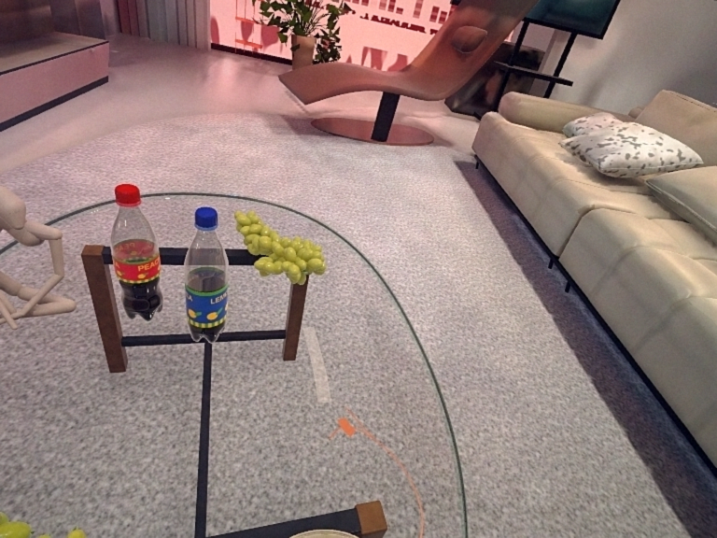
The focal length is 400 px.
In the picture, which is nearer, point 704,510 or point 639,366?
point 704,510

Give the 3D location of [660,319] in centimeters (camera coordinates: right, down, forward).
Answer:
(93.2, 15.7, 123.1)

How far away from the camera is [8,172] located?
5.364 ft

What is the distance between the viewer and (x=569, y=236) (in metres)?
1.714

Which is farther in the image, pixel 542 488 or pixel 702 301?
pixel 702 301

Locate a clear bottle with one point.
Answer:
(130, 267)

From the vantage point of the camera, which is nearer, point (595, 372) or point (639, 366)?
point (639, 366)

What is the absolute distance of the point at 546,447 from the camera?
1078 millimetres

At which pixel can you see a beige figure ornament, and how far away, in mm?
(23, 235), 571 mm

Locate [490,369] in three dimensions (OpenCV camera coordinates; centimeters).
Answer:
(42.1, 32.0, 127.3)

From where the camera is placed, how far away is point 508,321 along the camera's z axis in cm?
149.2

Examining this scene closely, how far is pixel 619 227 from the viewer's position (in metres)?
1.471

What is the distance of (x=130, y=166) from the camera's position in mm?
1866

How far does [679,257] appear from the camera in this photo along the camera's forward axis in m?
1.353

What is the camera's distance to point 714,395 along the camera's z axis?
3.440 ft

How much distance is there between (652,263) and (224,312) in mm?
1355

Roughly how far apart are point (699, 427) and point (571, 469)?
0.378m

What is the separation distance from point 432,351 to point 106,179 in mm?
1547

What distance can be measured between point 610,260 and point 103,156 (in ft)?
7.318
